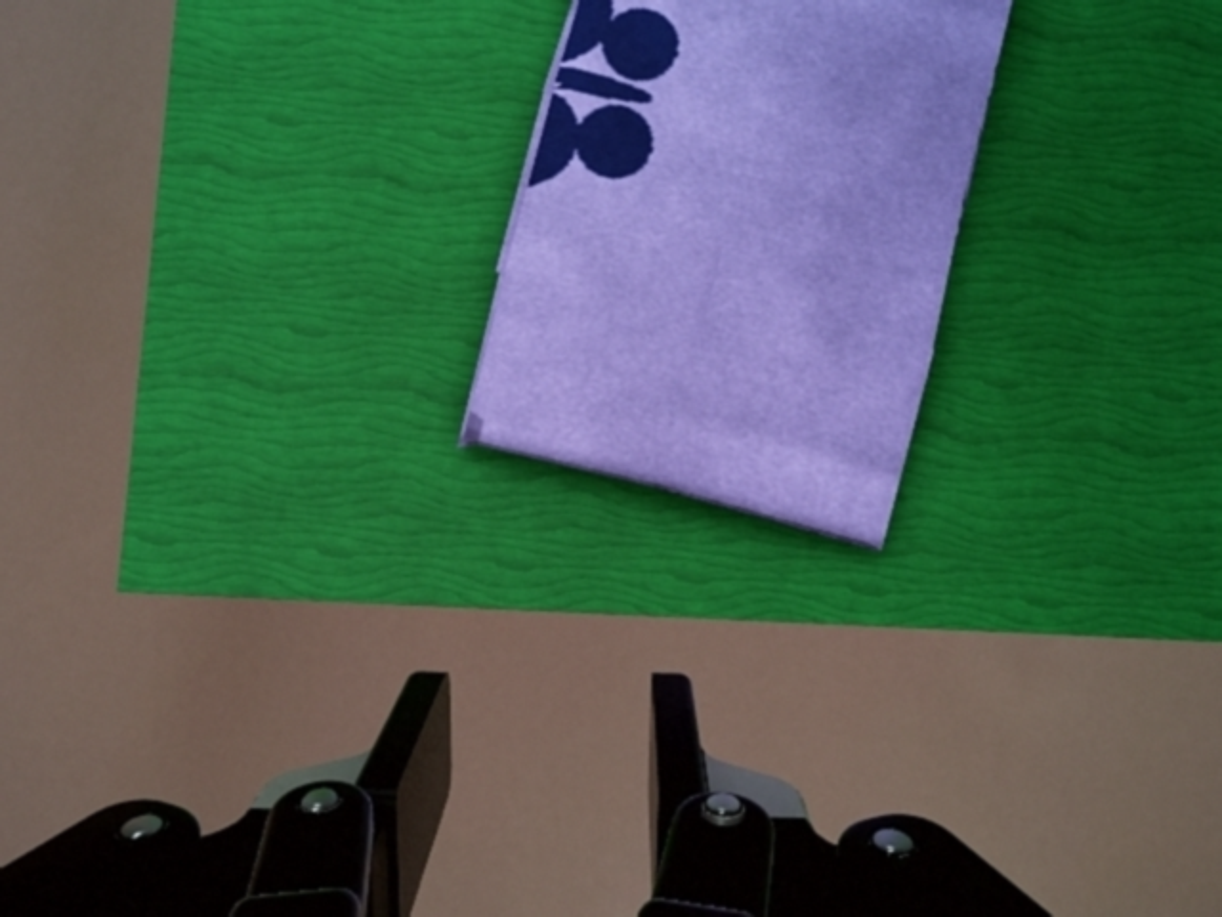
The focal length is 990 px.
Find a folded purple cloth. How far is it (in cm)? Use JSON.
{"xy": [827, 136], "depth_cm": 36.5}
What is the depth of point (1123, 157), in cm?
37.9
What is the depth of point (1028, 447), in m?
0.366
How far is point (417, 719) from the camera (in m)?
0.142
